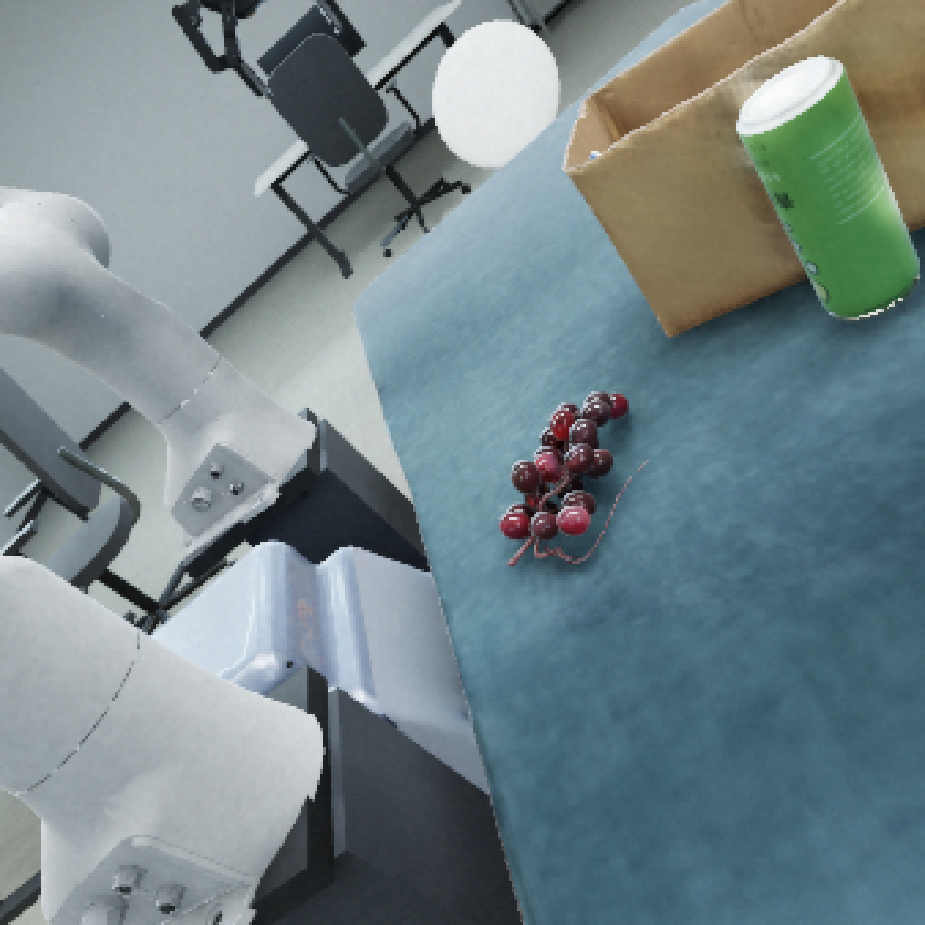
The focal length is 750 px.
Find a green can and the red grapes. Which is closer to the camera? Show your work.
Green can: pixel (833, 176), depth ~ 40.5 cm
Red grapes: pixel (554, 466), depth ~ 50.7 cm
Compare the depths: 40.5 < 50.7
Closer to the camera: green can
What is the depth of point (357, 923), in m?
0.495
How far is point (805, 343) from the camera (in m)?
0.485
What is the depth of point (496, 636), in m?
0.491
